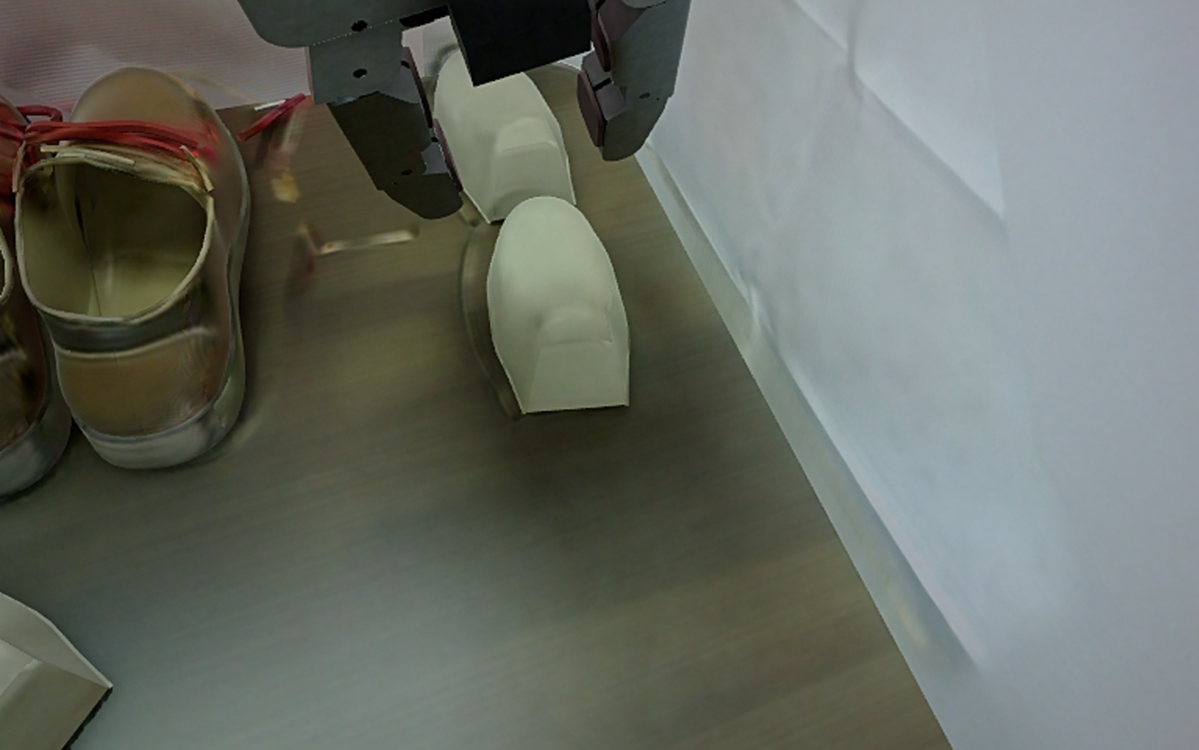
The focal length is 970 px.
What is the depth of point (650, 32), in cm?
36.8
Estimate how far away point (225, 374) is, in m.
0.487
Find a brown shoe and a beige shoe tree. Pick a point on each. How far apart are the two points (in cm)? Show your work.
Brown shoe: pixel (116, 313), depth ≈ 50.6 cm
Beige shoe tree: pixel (581, 350), depth ≈ 49.4 cm
Difference across the image ≈ 24.3 cm
Depth difference = 50.6 - 49.4 = 1.2 cm
Distance = √(difference across the image² + depth difference²) = √(24.3² + 1.2²) = 24.3 cm
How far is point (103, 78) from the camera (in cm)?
57.2
